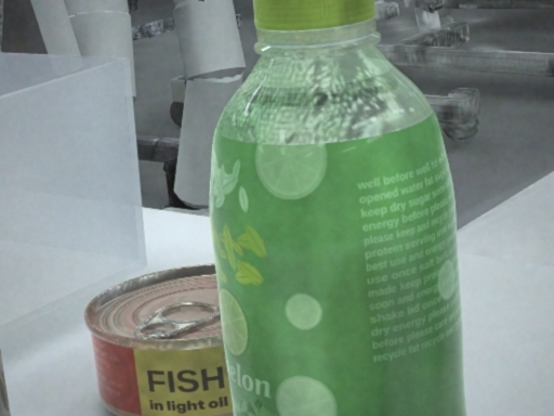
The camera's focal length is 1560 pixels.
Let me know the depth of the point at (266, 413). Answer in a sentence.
From the viewpoint of this photo, the point at (266, 413) is 0.392 m away.
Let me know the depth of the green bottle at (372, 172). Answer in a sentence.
From the viewpoint of this photo, the green bottle at (372, 172) is 0.370 m away.
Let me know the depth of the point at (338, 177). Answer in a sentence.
From the viewpoint of this photo, the point at (338, 177) is 0.368 m away.
